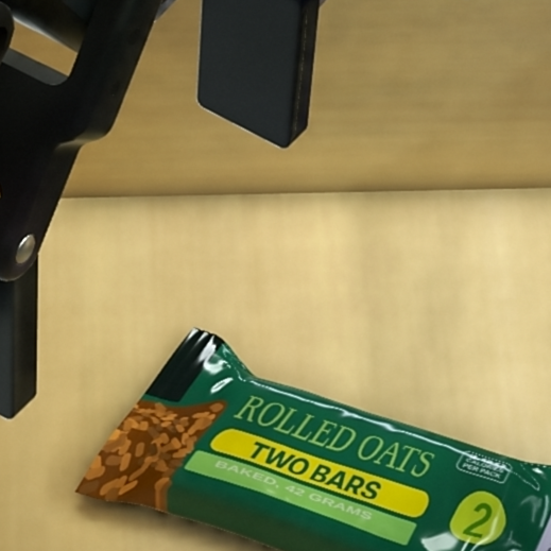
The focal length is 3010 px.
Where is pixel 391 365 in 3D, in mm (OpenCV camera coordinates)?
(33, 25, 848)

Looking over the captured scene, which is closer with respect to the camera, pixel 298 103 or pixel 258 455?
pixel 298 103

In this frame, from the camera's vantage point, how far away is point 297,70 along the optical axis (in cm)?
55.1

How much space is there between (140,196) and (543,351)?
0.422 ft

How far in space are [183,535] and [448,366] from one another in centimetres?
9.5

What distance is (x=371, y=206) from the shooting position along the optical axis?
2.914ft

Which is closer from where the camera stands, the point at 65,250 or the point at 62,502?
the point at 62,502

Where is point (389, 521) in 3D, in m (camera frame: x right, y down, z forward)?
(0.030, 0.064, 0.786)

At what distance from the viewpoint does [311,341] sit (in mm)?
853

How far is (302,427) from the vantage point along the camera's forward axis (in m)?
0.80

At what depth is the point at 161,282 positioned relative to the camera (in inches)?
34.10

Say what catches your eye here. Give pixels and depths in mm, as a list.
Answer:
- green snack bar (342, 502): 790 mm

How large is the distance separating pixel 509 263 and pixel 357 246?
44 millimetres

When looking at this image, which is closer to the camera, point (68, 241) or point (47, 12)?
point (47, 12)

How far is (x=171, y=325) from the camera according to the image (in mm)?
856

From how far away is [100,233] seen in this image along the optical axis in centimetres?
87.8

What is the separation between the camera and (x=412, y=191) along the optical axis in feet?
2.93

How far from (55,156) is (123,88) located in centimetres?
1.5
